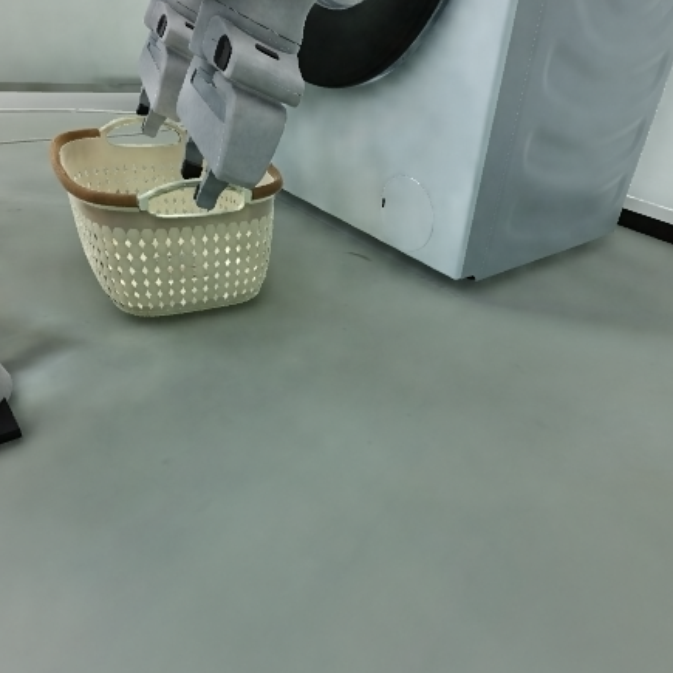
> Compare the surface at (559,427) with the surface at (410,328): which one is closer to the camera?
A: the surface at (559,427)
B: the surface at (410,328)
A
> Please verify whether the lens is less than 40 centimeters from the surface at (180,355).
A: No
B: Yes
A
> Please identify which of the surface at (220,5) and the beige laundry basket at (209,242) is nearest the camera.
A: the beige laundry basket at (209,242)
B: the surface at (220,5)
B
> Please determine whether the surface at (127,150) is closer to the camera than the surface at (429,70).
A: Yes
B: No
B
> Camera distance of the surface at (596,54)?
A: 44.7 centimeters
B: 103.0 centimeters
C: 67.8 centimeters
C
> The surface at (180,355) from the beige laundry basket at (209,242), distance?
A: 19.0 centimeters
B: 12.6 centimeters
B
